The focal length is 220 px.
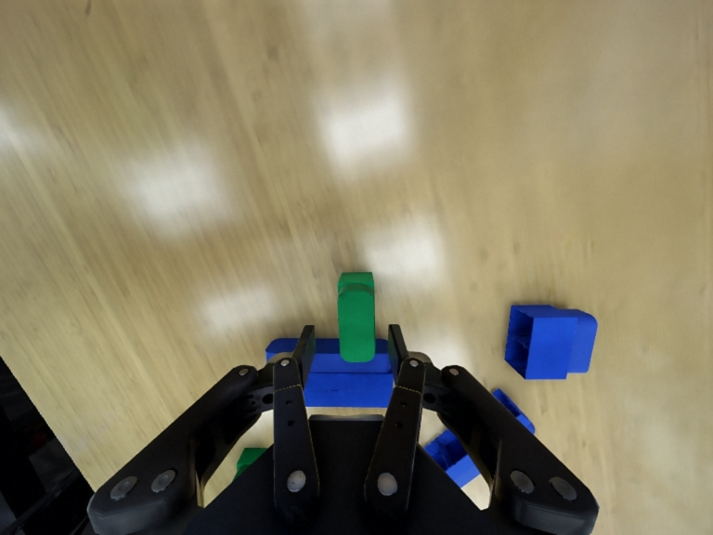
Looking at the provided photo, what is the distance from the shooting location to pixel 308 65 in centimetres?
18.6

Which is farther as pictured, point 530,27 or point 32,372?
point 32,372

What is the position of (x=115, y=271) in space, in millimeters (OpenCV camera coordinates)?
(-250, 4, 227)

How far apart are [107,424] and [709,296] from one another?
0.68m

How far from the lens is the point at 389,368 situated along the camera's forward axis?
21.2 cm

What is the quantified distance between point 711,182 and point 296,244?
0.38m

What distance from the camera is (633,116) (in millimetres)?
188

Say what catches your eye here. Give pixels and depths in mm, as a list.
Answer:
- small blue block [563, 347]: 198 mm
- green block [359, 309]: 167 mm
- long blue block [316, 397]: 214 mm

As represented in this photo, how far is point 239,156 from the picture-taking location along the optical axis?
0.20 meters

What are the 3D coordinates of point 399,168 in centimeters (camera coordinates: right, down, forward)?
(4.0, -9.1, 20.1)

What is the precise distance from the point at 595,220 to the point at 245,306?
354mm

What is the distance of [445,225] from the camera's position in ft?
0.69

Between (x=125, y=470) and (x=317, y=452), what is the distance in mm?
57

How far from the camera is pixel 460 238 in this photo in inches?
8.35

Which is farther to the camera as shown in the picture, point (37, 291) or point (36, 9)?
point (37, 291)

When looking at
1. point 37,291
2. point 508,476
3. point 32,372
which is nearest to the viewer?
point 508,476

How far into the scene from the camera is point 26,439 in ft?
1.50

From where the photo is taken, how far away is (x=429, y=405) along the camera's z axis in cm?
10.8
